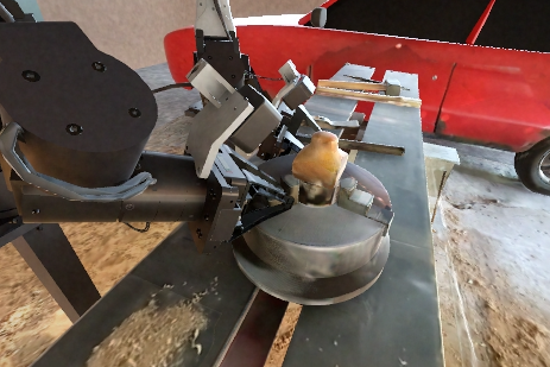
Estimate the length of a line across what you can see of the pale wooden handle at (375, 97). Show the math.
Actual size ≈ 33.4 cm
Edge pixels: (316, 90), (421, 103)
Apparent size = √((421 − 316)² + (103 − 90)²) = 106 px
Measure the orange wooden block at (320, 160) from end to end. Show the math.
Actual size ≈ 5.7 cm
Edge pixels: (310, 182), (334, 134)
Apparent size = √((334 − 310)² + (182 − 134)²) = 54 px
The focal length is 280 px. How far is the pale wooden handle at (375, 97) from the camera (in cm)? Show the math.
Distance = focal length × actual size / apparent size = 280 × 33.4 / 106 = 88.2 cm
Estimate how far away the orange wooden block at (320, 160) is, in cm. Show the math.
Distance = focal length × actual size / apparent size = 280 × 5.7 / 54 = 29.6 cm
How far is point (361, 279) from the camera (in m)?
0.300
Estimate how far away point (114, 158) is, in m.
0.128
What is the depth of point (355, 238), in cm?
27.4
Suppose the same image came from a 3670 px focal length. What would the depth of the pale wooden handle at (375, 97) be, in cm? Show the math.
Distance = focal length × actual size / apparent size = 3670 × 33.4 / 106 = 1156.4 cm
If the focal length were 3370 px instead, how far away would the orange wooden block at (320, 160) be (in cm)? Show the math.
Distance = focal length × actual size / apparent size = 3370 × 5.7 / 54 = 355.7 cm
